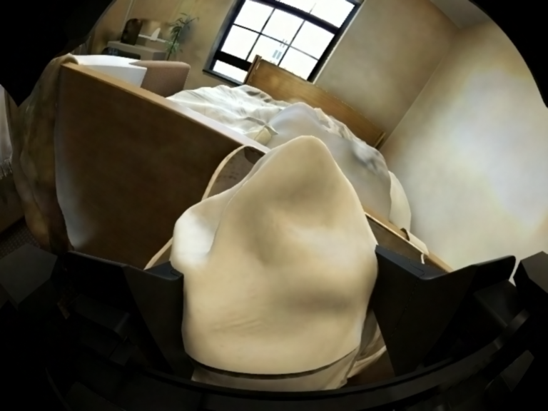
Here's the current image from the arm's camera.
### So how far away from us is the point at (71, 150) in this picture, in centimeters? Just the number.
20.0

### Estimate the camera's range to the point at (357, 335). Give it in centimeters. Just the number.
6.2

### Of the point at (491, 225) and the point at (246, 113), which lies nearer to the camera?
point at (491, 225)

